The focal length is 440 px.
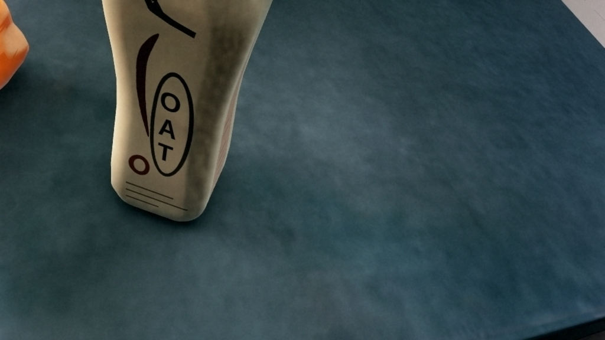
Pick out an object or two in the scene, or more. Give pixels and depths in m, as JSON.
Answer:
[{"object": "cream bottle", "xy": [159, 160], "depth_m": 0.229}]

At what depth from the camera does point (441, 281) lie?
0.316m

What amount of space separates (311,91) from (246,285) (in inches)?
7.57

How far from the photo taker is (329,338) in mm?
267

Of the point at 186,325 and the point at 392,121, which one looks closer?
the point at 186,325

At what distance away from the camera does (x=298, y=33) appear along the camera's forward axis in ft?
1.434

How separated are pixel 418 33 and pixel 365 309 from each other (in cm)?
34.8

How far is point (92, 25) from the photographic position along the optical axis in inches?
14.06

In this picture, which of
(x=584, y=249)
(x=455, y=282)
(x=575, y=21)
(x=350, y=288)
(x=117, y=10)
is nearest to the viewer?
(x=117, y=10)

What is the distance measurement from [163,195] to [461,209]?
9.46 inches

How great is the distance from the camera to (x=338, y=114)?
1.267 feet

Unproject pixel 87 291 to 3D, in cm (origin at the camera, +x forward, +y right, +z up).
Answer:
(24.0, -11.8, -6.7)

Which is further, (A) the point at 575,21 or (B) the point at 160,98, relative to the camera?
(A) the point at 575,21

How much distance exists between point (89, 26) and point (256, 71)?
0.139 meters

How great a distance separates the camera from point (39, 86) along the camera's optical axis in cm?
30.8

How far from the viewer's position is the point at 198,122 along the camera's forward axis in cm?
20.4

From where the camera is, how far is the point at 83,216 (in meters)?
0.263

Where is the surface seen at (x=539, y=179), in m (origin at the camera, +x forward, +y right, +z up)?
(0.420, 0.227, -0.009)
